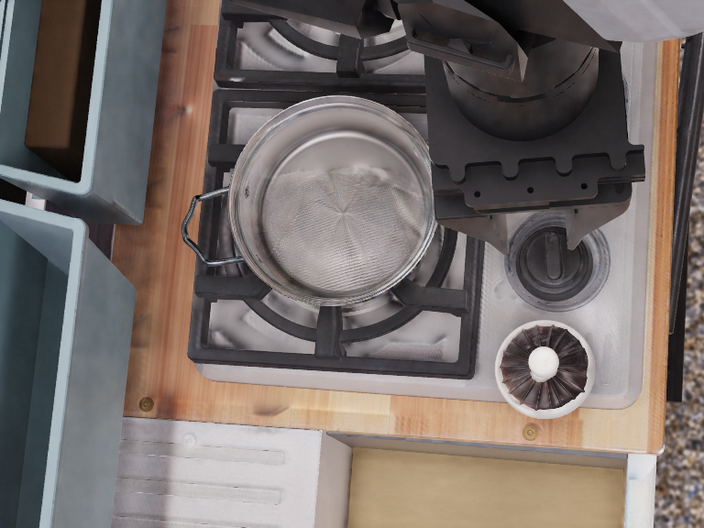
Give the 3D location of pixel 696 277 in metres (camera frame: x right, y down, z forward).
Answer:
(0.280, 0.011, 1.265)

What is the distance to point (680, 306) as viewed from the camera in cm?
112.5

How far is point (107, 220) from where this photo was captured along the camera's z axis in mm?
722

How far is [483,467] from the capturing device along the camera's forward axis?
2.699ft

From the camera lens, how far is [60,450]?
59.9 cm

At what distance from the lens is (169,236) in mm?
779

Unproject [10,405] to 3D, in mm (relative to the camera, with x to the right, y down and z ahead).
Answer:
(-143, 59, 651)

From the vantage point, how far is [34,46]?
0.657 metres

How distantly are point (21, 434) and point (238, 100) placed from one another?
203 mm

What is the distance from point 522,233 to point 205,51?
0.626 ft

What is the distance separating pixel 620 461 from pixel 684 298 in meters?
0.394

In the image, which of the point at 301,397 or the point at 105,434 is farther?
the point at 301,397

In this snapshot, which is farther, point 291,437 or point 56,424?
point 291,437

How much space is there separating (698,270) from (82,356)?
0.744 m

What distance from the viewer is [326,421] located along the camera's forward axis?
2.457 ft

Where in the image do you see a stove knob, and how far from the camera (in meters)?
(538,257), 0.723 meters

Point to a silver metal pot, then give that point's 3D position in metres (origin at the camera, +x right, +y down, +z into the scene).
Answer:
(339, 207), at (-0.006, -0.027, 0.735)

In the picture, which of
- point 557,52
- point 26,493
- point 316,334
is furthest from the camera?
point 316,334

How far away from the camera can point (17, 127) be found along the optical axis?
64.3 centimetres
